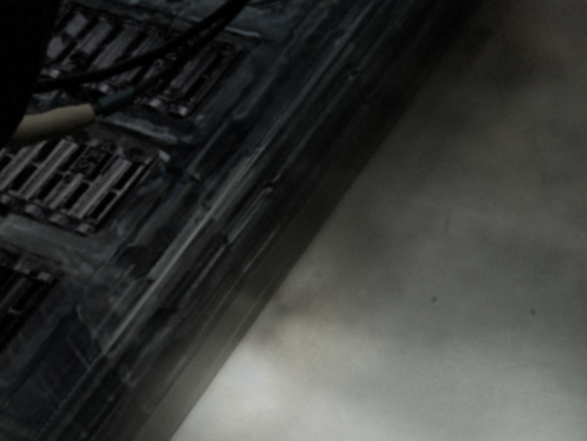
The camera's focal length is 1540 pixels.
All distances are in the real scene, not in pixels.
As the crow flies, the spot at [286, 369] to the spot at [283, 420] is 3.8 cm.
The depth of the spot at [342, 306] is 98.4 cm.
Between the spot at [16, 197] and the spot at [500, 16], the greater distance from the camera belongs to the spot at [500, 16].
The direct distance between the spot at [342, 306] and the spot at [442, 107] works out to 17.7 cm.
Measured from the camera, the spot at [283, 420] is 94.0 cm away.
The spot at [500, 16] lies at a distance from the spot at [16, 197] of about 38.5 cm.
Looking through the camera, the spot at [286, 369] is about 96.4 cm away.
